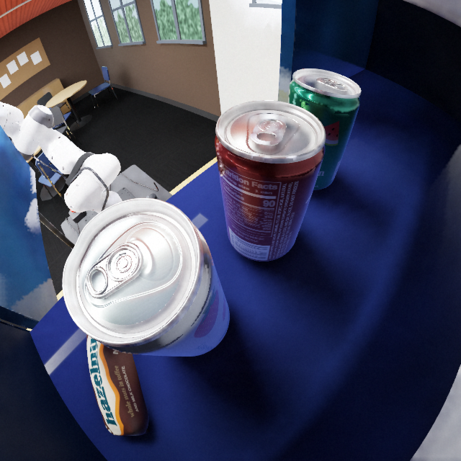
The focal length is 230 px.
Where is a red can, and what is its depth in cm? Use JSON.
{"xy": [263, 194], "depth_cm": 10.5}
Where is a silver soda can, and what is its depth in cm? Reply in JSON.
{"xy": [163, 263], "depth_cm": 7.0}
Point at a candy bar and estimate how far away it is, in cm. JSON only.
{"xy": [113, 385], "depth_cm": 11.2}
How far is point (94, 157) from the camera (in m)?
0.68
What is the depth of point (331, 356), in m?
0.13
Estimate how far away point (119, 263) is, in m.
0.07
